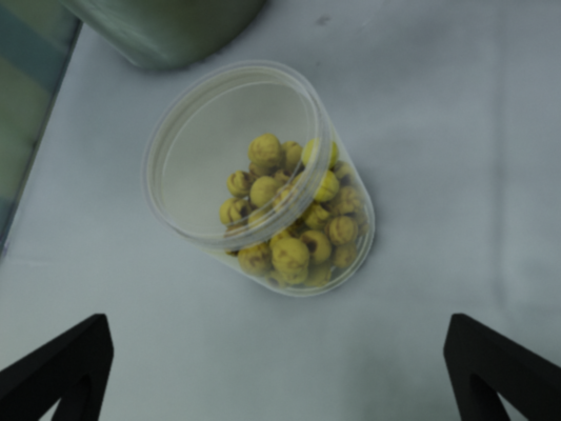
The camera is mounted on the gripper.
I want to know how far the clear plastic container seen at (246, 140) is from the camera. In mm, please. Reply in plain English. The z-distance from the camera to the clear plastic container seen at (246, 140) is 203 millimeters.
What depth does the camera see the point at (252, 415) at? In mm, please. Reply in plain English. The camera sees the point at (252, 415) at a depth of 274 millimeters.
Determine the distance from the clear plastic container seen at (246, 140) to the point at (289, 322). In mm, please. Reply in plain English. Taking depth into account, the clear plastic container seen at (246, 140) and the point at (289, 322) are 138 millimeters apart.
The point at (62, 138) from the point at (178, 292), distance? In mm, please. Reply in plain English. Straight-line distance, the point at (62, 138) to the point at (178, 292): 244 millimeters.
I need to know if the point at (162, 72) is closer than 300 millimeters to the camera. No.
